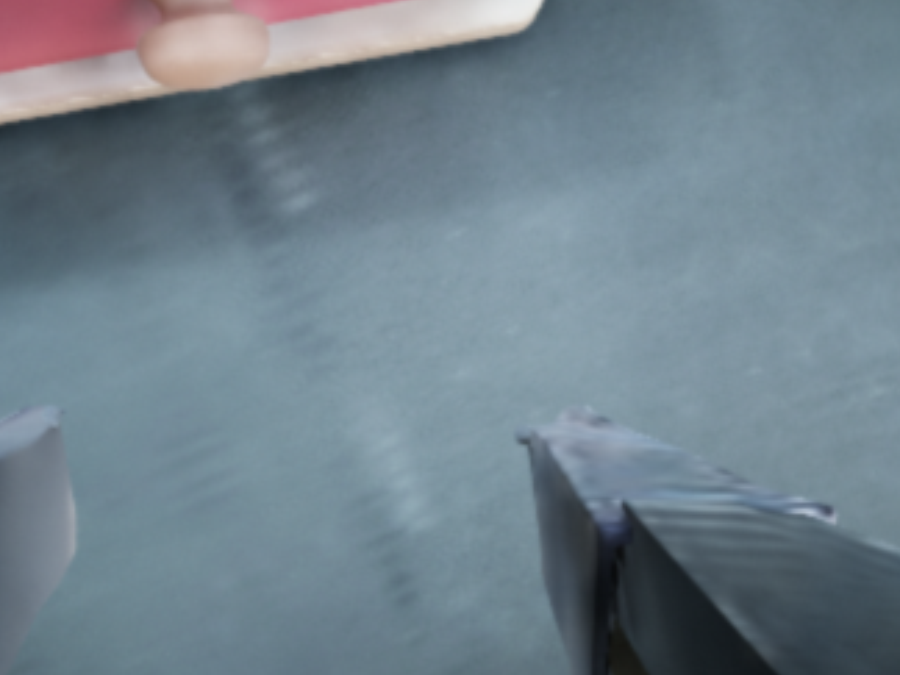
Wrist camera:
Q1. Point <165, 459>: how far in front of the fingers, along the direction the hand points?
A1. 4.7 inches

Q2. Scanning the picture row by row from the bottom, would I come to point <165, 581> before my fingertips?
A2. Yes

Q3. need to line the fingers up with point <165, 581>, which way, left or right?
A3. Left

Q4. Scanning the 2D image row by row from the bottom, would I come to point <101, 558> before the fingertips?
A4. Yes

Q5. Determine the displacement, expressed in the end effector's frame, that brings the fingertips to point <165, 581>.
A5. 2.0 inches left / 4.3 inches down / 4.1 inches forward

